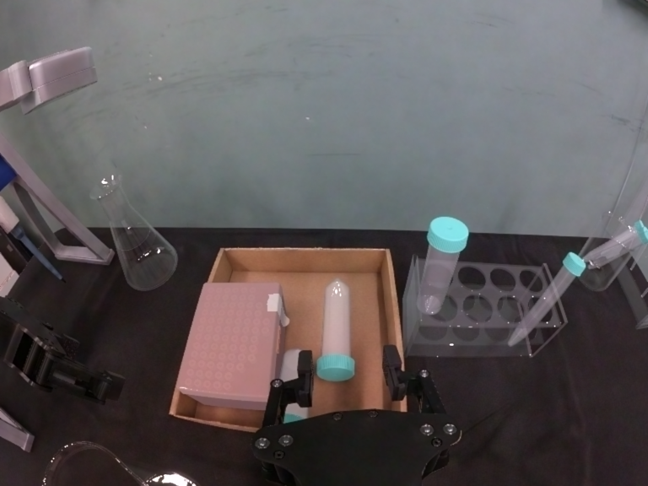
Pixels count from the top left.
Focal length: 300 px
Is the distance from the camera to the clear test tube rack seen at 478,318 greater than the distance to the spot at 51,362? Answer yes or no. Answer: yes
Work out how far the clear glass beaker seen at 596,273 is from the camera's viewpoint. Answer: about 28.2 cm
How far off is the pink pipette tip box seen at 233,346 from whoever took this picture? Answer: about 23.5 cm
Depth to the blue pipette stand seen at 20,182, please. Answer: about 24.6 cm
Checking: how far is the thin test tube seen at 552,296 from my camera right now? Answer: about 21.3 cm
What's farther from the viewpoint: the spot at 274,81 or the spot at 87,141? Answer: the spot at 87,141
